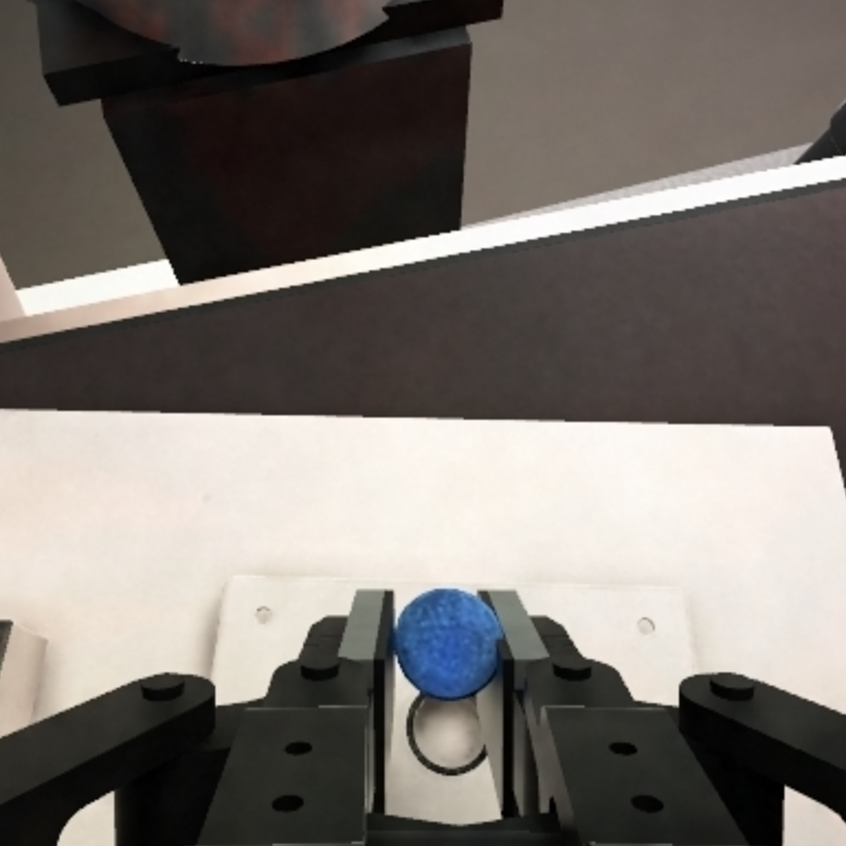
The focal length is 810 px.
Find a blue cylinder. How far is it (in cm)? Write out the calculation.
Pixel: (436, 625)
Edge pixels: (449, 588), (449, 700)
Apparent span = 700 - 588 = 112 px
Real span: about 1.6 cm
Distance = focal length * real span / apparent span = 810 * 1.6 / 112 = 11.6 cm
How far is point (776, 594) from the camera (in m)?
0.203
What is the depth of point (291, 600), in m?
0.195
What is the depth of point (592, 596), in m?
0.195
